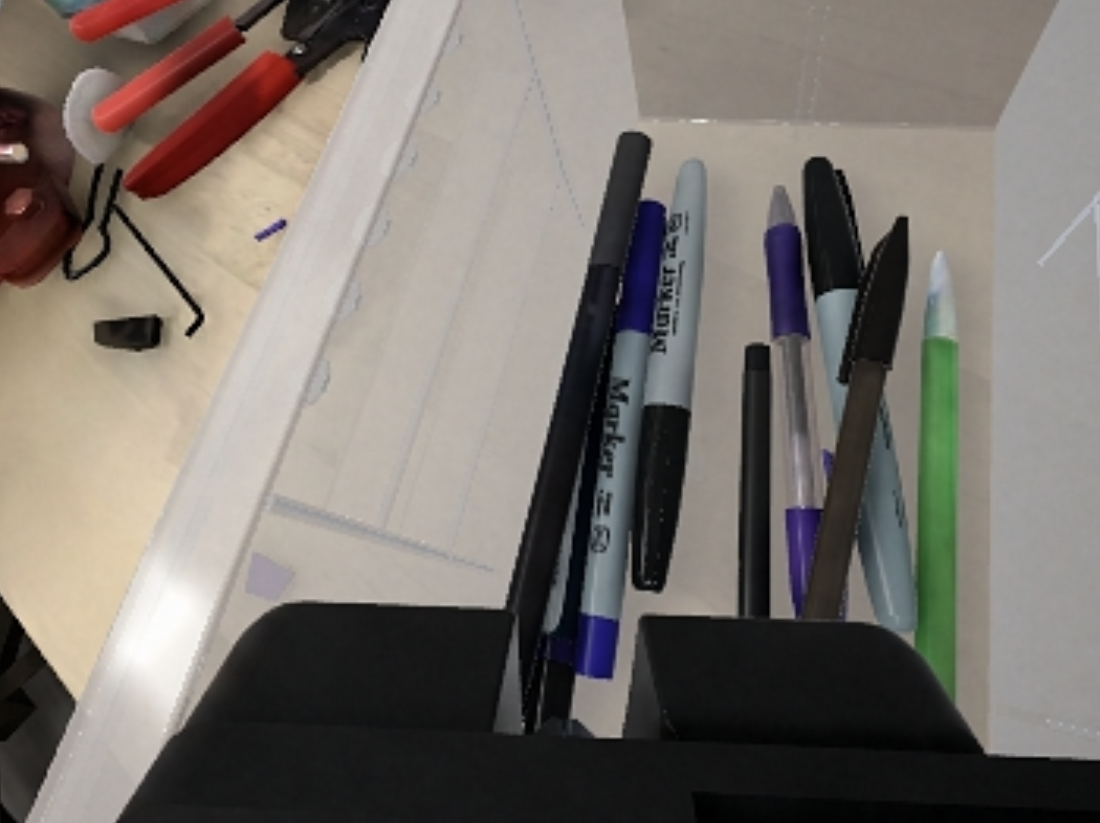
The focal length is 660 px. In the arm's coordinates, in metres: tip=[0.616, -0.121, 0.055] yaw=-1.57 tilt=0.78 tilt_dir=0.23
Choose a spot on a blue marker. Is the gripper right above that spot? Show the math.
Blue marker: at (595, 654)
Going straight down, the gripper lands at: (585, 723)
Error right in the picture ≈ 0.005 m
Error up in the picture ≈ 0.016 m
Picture right, in the arm's axes = (cos(yaw), sin(yaw)) = (cos(-1.57), sin(-1.57)) = (0.001, -1.000)
Picture up, in the arm's axes = (-sin(yaw), cos(yaw)) = (1.000, 0.001)
Move = error right × picture right + error up × picture up = 0.005 × (0.001, -1.000) + 0.016 × (1.000, 0.001) = (0.016, -0.005) m
Target = tip + move = (0.616, -0.121) + (0.016, -0.005) = (0.632, -0.126) m
Length of the move = √(0.016² + (-0.005)²) = 0.017 m
Lined up (within 0.02 m)? 0.017 < 0.02, so yes
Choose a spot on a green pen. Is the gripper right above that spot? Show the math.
Green pen: at (931, 541)
Going straight down, the gripper lands at: (585, 723)
Error right in the picture ≈ 0.085 m
Error up in the picture ≈ 0.044 m
Picture right, in the arm's axes = (cos(yaw), sin(yaw)) = (cos(-1.57), sin(-1.57)) = (0.001, -1.000)
Picture up, in the arm's axes = (-sin(yaw), cos(yaw)) = (1.000, 0.001)
Move = error right × picture right + error up × picture up = 0.085 × (0.001, -1.000) + 0.044 × (1.000, 0.001) = (0.044, -0.085) m
Target = tip + move = (0.616, -0.121) + (0.044, -0.085) = (0.660, -0.206) m
Length of the move = √(0.044² + (-0.085)²) = 0.096 m
Lined up (within 0.02 m)? 0.096 ≥ 0.02, so no
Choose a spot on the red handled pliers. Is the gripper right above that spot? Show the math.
Red handled pliers: at (293, 70)
Going straight down, the gripper lands at: (585, 723)
Error right in the picture ≈ -0.135 m
Error up in the picture ≈ 0.249 m
Picture right, in the arm's axes = (cos(yaw), sin(yaw)) = (cos(-1.57), sin(-1.57)) = (0.001, -1.000)
Picture up, in the arm's axes = (-sin(yaw), cos(yaw)) = (1.000, 0.001)
Move = error right × picture right + error up × picture up = -0.135 × (0.001, -1.000) + 0.249 × (1.000, 0.001) = (0.249, 0.135) m
Target = tip + move = (0.616, -0.121) + (0.249, 0.135) = (0.865, 0.014) m
Length of the move = √(0.249² + 0.135²) = 0.283 m
Lined up (within 0.02 m)? 0.283 ≥ 0.02, so no
